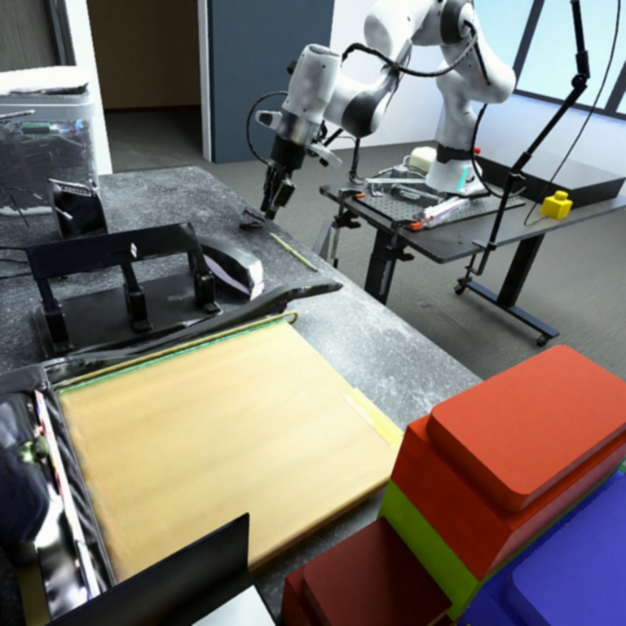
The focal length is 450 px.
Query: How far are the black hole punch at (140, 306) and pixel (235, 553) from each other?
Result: 44cm.
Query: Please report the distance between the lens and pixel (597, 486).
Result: 40cm.
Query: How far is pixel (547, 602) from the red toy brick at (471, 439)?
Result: 11cm.
